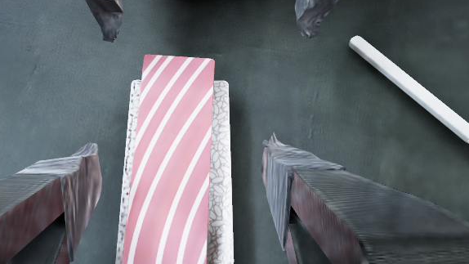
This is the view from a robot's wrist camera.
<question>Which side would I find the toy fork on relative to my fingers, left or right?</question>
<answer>right</answer>
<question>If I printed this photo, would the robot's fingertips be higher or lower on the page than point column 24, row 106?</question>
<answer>lower</answer>
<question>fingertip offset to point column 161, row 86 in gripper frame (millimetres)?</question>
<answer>left by 9, up by 4, forward by 36</answer>
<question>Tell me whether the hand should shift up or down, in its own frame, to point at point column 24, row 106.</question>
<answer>down</answer>
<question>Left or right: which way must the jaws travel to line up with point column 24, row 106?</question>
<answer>left</answer>
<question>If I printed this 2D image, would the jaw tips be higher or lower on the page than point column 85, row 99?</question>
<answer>lower</answer>
